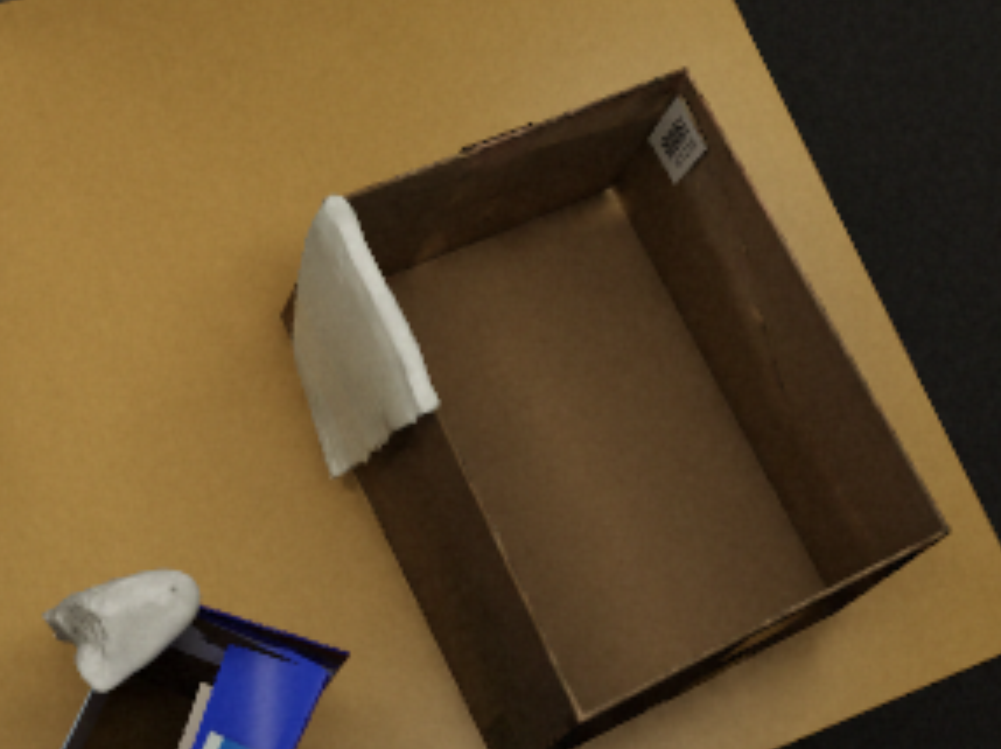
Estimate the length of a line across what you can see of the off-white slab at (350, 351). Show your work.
True span ≈ 18.3 cm
Opposite edges: (307, 238), (385, 440)
Span in pixels = √((385 − 307)² + (440 − 238)²) = 217 px
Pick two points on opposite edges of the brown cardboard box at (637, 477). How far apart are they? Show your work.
True span ≈ 48.7 cm
Opposite edges: (470, 143), (731, 664)
Span in pixels = √((731 − 470)² + (664 − 143)²) = 583 px
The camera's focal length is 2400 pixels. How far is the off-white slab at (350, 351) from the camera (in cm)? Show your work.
Distance from the camera = focal length × true span / span in pixels = 2400 × 18.3 / 217 = 202.4 cm
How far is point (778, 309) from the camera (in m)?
2.13
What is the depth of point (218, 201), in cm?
227.2
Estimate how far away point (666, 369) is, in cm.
229.1
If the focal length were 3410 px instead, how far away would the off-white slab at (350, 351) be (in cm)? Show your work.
Distance from the camera = focal length × true span / span in pixels = 3410 × 18.3 / 217 = 287.6 cm
